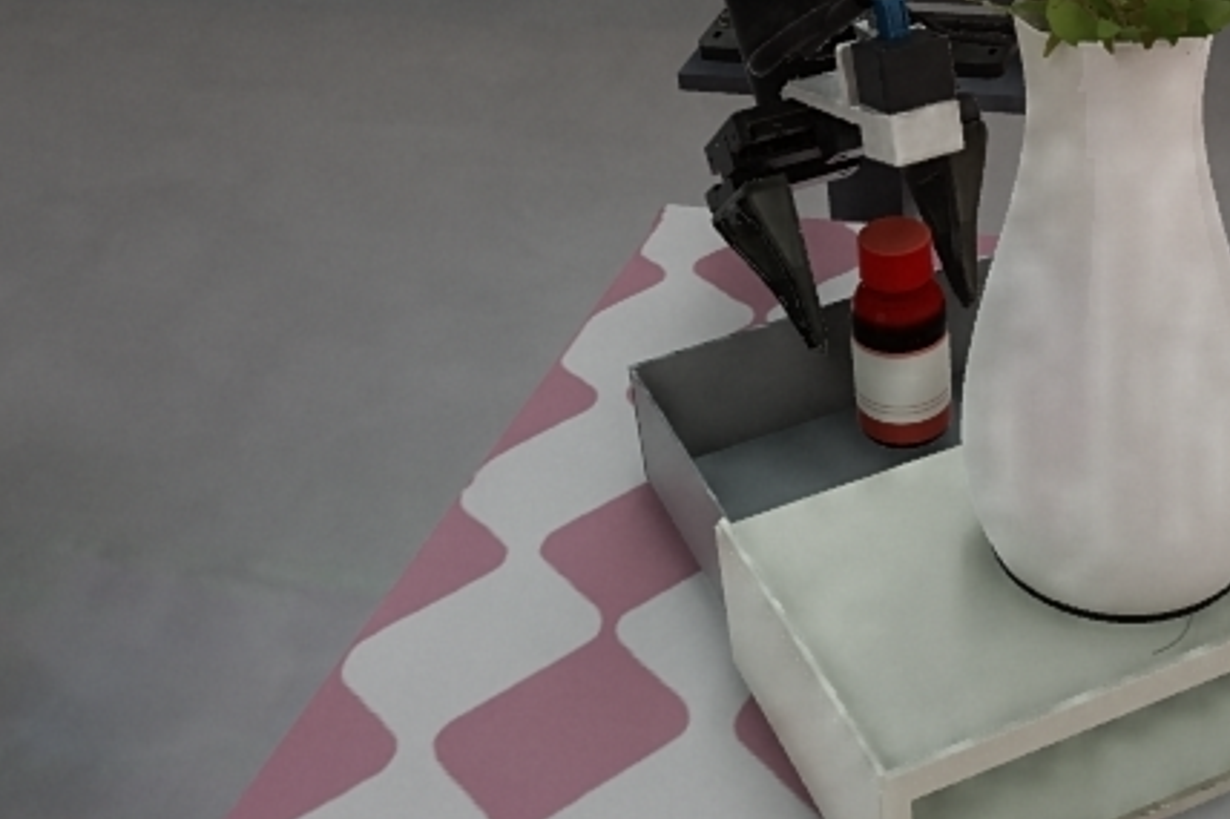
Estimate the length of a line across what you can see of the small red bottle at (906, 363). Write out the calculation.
True size ≈ 4.2 cm
Edge pixels: (853, 367), (950, 361)
Size in pixels = √((950 − 853)² + (367 − 361)²) = 97 px
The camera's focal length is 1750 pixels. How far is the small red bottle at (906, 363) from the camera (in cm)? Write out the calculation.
Depth = focal length × true size ÷ size in pixels = 1750 × 4.2 ÷ 97 = 75.8 cm
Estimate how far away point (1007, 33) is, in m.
1.071
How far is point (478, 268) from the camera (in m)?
2.457
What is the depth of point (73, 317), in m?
2.443
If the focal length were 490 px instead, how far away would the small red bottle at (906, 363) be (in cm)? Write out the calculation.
Depth = focal length × true size ÷ size in pixels = 490 × 4.2 ÷ 97 = 21.2 cm
